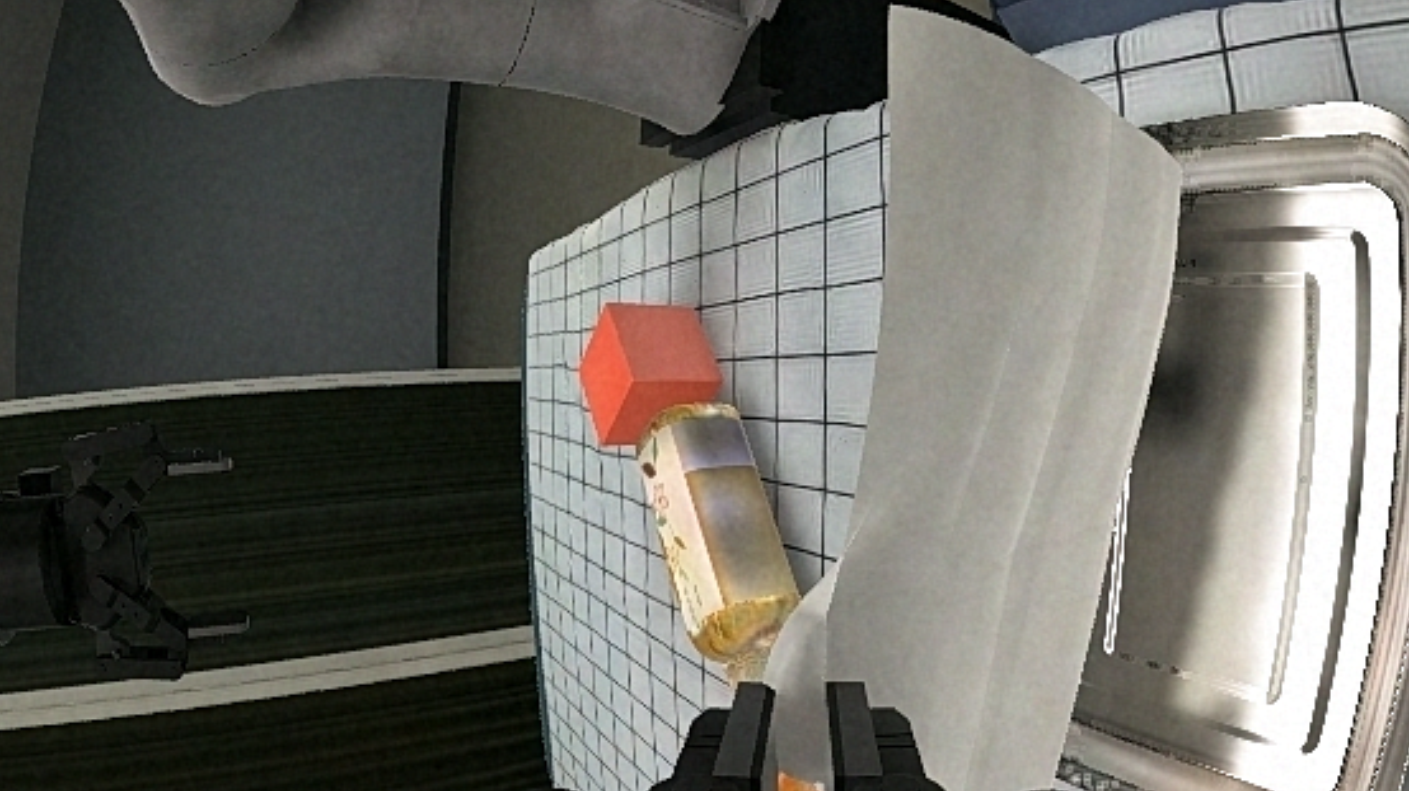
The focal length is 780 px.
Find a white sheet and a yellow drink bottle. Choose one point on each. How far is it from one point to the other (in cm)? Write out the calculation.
White sheet: pixel (957, 540), depth ≈ 16.0 cm
Yellow drink bottle: pixel (695, 448), depth ≈ 45.5 cm
Gap across the image ≈ 10.7 cm
Depth gap = 45.5 - 16.0 = 29.5 cm
Straight-line distance = √(gap across the image² + depth gap²) = √(10.7² + 29.5²) = 31.4 cm
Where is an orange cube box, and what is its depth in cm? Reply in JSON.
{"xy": [624, 370], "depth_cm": 47.8}
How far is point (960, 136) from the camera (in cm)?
12.1
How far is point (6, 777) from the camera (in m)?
0.613
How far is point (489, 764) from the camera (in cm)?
103.0
